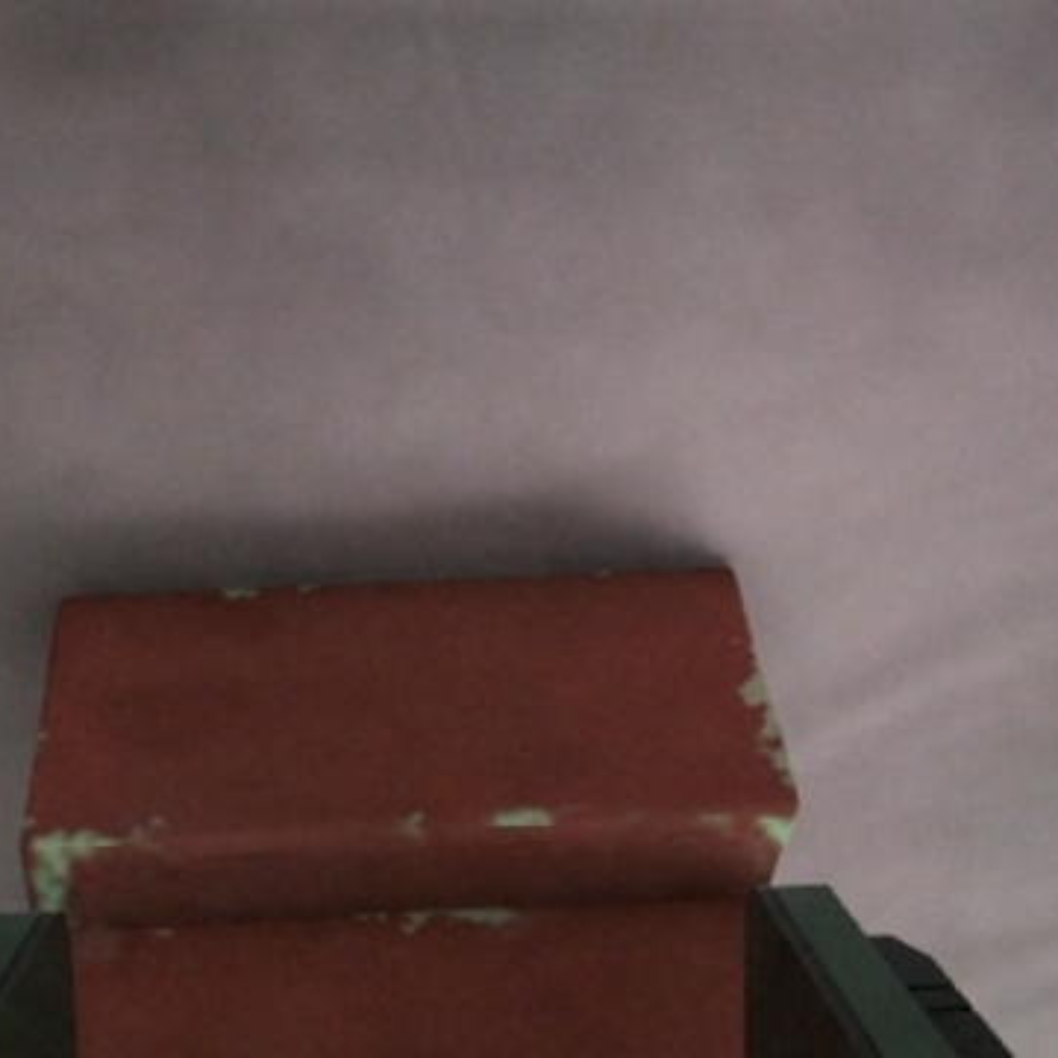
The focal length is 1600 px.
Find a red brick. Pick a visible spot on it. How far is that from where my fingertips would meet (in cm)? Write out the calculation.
Where the fingertips would meet: pixel (410, 1004), depth ≈ 14.6 cm
Red brick: pixel (683, 750), depth ≈ 23.8 cm
Ahead = object depth − fingertip depth = 23.8 − 14.6 = 9.2 cm
Right of the fingertips ≈ 3.9 cm
Down from the fingertips ≈ -1.0 cm
Distance = √(ahead² + right² + down²) = √(9.2² + 3.9² + (-1.0)²) = 10.0 cm
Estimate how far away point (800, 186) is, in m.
0.223
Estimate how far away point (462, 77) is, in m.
0.210
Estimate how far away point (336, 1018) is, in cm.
22.7
